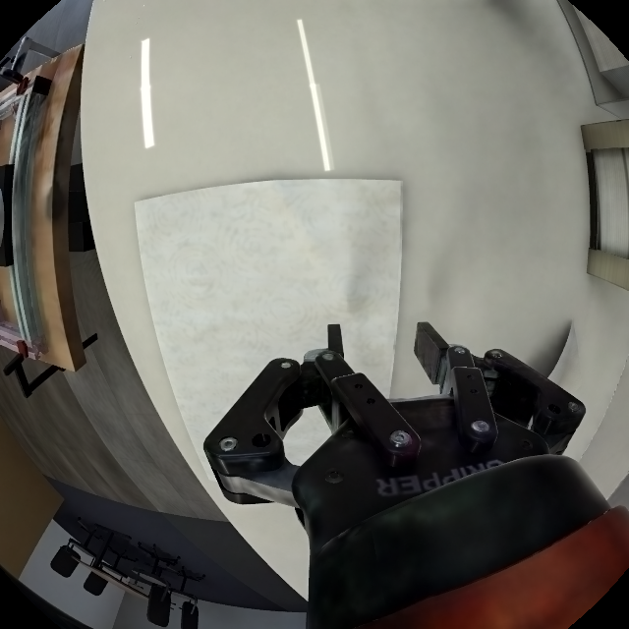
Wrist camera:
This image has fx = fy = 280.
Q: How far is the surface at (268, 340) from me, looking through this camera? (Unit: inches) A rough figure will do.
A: 8 in from the camera.
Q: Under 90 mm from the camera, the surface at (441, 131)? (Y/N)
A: N
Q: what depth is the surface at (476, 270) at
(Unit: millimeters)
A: About 176 mm.
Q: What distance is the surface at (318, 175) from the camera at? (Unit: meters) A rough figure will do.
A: 0.16 m.
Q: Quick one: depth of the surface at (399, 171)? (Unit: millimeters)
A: I'd estimate 154 mm.
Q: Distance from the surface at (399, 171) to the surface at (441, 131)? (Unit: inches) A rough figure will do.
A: Just about 2 in.
